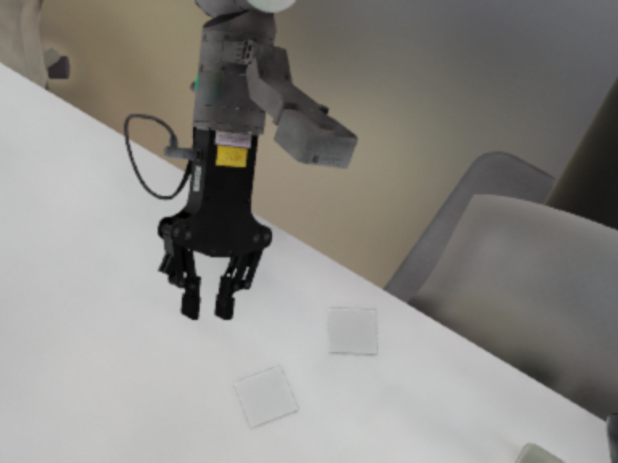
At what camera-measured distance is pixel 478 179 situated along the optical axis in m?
1.545

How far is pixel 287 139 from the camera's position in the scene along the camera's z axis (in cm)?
55.9

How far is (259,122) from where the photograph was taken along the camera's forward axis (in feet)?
2.164

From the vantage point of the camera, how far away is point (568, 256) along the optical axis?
796 millimetres

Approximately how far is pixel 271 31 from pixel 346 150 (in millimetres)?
145

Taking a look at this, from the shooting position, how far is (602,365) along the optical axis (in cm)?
85.3

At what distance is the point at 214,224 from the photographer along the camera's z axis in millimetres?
665

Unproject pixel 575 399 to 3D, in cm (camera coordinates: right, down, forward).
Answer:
(27.5, 17.4, 89.7)

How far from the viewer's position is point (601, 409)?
2.910ft

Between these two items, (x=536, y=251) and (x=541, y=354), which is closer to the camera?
(x=536, y=251)

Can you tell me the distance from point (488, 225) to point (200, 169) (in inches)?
11.48

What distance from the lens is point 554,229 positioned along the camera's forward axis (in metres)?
0.785

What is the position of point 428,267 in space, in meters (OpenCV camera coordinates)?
(0.201, 0.061, 1.449)

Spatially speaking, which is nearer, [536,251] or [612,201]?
[536,251]

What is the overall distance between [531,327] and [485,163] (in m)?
0.742

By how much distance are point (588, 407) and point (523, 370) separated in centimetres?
7.4

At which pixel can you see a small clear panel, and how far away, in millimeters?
(259, 404), 812 millimeters

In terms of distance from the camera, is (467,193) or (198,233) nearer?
(198,233)
